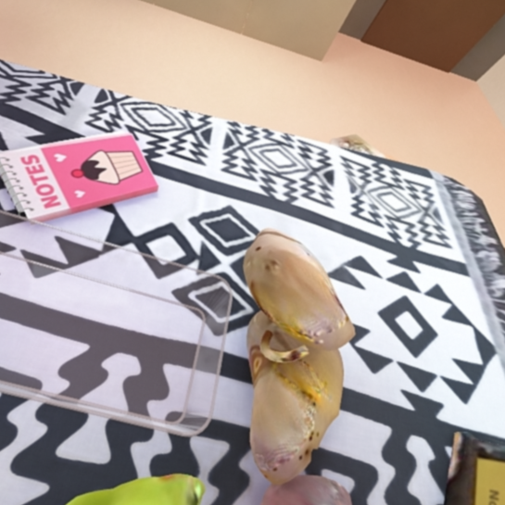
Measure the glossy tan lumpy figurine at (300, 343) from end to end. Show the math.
Physical span ≈ 14.2 cm
Edges: (296, 240), (306, 466)
Span in pixels = √((306 - 296)² + (466 - 240)²) = 226 px
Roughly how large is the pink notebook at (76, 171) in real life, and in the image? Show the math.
Physical span ≈ 12.7 cm
Edges: (7, 190), (142, 154)
Span in pixels = √((142 - 7)² + (190 - 154)²) = 140 px
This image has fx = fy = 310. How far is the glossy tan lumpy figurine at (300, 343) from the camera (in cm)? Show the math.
Distance = focal length × physical span / span in pixels = 310 × 14.2 / 226 = 19.5 cm
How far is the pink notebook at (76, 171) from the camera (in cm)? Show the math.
Distance = focal length × physical span / span in pixels = 310 × 12.7 / 140 = 28.1 cm
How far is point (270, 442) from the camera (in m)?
0.183
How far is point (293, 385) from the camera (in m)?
0.192
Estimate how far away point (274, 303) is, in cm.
18.4
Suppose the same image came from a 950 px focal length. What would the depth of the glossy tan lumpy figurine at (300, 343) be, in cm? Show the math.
Distance = focal length × physical span / span in pixels = 950 × 14.2 / 226 = 59.7 cm
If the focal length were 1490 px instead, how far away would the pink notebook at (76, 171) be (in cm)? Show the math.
Distance = focal length × physical span / span in pixels = 1490 × 12.7 / 140 = 135.2 cm
